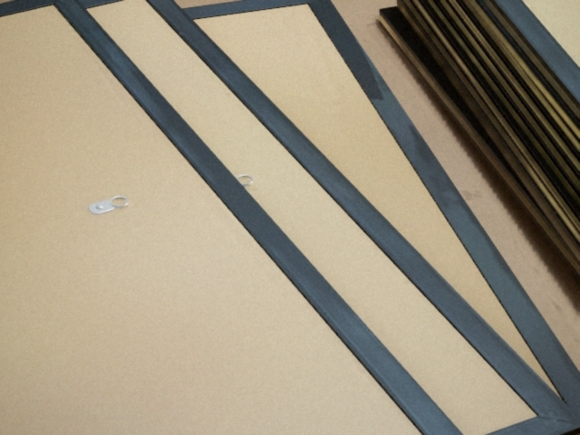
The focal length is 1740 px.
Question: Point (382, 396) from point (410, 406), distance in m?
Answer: around 0.017 meters

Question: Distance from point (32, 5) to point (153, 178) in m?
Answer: around 0.260 meters

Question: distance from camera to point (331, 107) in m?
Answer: around 1.240 meters

